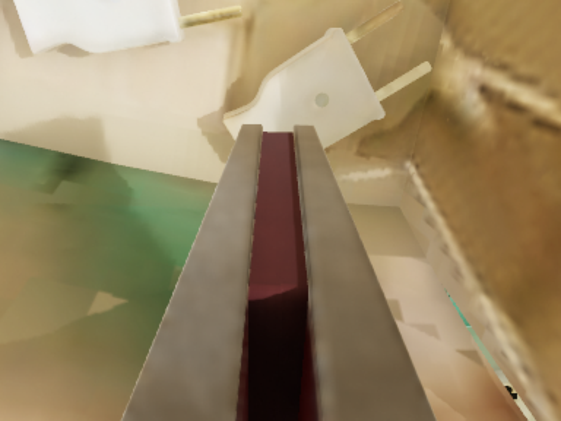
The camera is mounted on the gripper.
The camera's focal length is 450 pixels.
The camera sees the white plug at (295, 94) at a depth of 129 millimeters.
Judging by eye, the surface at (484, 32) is 120 millimeters from the camera.
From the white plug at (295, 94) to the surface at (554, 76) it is 61 millimeters.
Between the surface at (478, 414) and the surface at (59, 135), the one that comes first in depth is the surface at (478, 414).
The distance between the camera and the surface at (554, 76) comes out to 98 millimeters.
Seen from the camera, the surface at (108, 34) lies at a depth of 119 millimeters.
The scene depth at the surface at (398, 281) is 134 millimeters.
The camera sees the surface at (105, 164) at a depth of 146 millimeters.
